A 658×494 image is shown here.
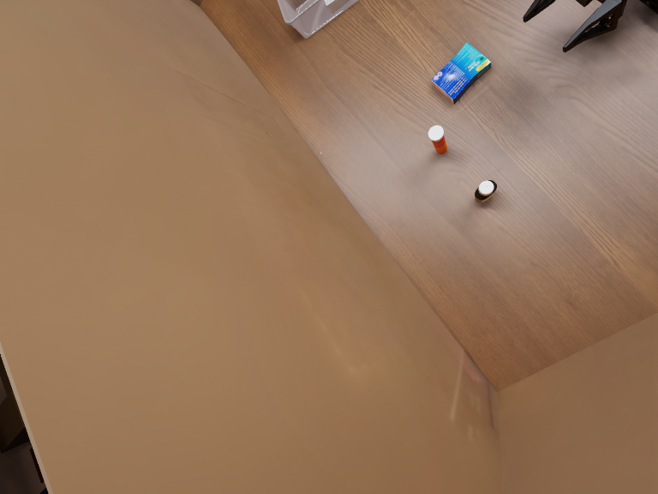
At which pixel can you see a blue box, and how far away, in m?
(473, 63), 0.756 m

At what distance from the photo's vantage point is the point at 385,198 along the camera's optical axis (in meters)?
0.884

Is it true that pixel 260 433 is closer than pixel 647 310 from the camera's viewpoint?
Yes

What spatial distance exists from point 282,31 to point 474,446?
1208 millimetres

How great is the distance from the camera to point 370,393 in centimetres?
43.0

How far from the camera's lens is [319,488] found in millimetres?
289

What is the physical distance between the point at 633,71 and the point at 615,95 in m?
0.052

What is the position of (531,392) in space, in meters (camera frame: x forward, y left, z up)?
(0.684, -0.440, -0.316)

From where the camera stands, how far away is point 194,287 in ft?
1.092

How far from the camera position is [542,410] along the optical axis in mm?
610

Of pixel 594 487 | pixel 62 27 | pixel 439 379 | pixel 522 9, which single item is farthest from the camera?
pixel 522 9

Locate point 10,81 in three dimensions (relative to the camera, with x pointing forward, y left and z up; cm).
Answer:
(33.1, 33.5, 17.3)

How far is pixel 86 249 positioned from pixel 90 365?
0.106 meters

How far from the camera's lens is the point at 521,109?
74.2 centimetres

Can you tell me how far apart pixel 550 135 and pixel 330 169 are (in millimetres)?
555

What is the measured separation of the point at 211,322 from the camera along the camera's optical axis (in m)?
0.320

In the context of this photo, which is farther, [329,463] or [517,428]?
[517,428]

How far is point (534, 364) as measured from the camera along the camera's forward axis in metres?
0.741
